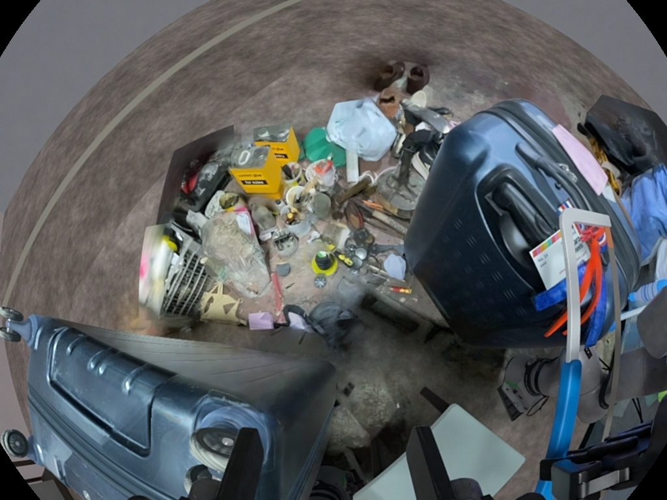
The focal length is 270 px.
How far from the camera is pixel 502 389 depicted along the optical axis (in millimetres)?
694

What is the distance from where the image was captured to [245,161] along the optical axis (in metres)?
0.916

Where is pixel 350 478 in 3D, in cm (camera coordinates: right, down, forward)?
(5.5, 76.1, 65.0)

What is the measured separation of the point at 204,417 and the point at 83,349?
8.78 inches

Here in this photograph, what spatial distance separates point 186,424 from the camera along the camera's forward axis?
17.0 centimetres

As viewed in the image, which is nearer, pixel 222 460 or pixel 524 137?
pixel 222 460

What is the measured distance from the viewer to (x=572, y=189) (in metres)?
0.248

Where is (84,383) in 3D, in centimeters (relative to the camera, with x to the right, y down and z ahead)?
(-30.3, 16.3, 19.0)

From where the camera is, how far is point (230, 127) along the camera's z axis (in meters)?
1.104

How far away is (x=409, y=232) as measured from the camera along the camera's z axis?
2.304ft

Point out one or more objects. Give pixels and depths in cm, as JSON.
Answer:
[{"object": "blue hacksaw", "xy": [563, 443], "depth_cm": 12.3}]

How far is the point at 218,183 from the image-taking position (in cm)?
107.6

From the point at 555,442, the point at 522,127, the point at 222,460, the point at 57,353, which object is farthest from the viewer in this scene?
the point at 522,127

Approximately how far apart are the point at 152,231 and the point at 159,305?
261 mm

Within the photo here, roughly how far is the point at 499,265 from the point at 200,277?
90.4cm

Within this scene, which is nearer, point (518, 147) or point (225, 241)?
point (518, 147)

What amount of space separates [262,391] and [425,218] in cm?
45.2

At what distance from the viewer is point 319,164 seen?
3.250ft
